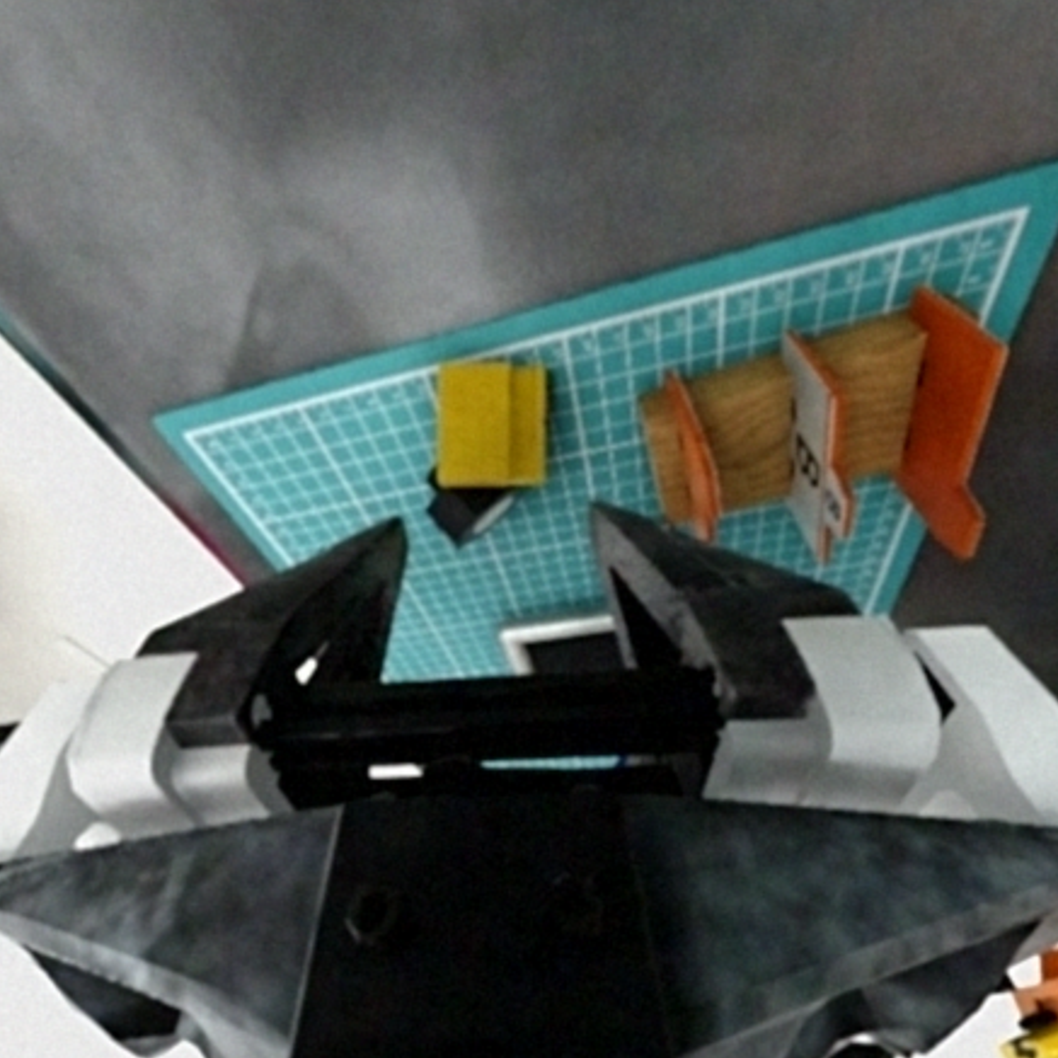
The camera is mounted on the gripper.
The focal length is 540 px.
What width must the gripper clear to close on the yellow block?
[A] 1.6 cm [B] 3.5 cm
[B] 3.5 cm
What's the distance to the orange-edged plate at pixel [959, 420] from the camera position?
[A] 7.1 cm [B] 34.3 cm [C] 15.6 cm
[C] 15.6 cm
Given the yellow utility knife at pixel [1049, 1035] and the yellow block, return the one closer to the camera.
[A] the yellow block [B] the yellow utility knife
[A] the yellow block
